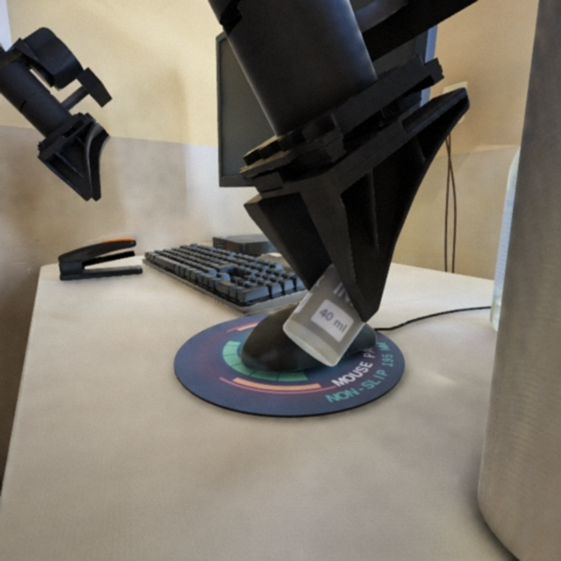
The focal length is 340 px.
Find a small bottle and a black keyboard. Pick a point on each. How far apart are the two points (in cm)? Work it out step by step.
Small bottle: at (328, 340), depth ≈ 17.6 cm
Black keyboard: at (220, 280), depth ≈ 46.9 cm
Gap across the image ≈ 11.1 cm
Depth gap = 46.9 - 17.6 = 29.3 cm
Distance = √(gap across the image² + depth gap²) = √(11.1² + 29.3²) = 31.3 cm
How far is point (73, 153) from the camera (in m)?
0.538
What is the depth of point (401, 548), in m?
0.131
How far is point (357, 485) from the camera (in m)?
0.160
